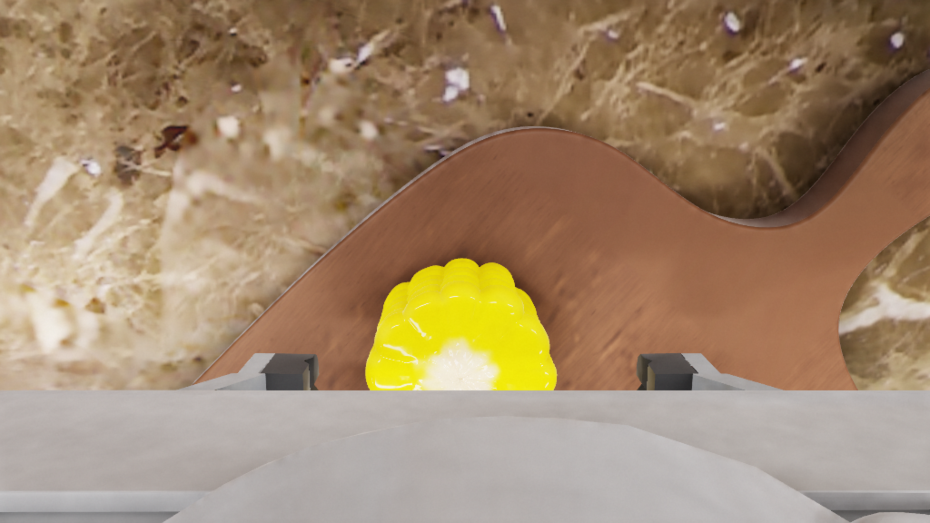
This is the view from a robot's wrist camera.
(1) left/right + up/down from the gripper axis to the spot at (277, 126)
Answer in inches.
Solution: It's 2.2in left and 2.4in up in the gripper's frame.
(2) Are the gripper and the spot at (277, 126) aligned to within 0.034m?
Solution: No.
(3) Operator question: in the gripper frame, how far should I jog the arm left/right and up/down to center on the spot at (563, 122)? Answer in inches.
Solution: The sideways and vertical offset from the gripper's axis to the spot at (563, 122) is 1.0in right and 2.4in up.
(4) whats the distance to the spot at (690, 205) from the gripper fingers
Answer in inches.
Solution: 3.0in in a straight line.
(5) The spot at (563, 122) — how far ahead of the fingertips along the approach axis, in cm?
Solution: Approximately 4.6cm.
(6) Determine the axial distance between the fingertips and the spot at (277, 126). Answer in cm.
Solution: 4.5cm along the approach axis.
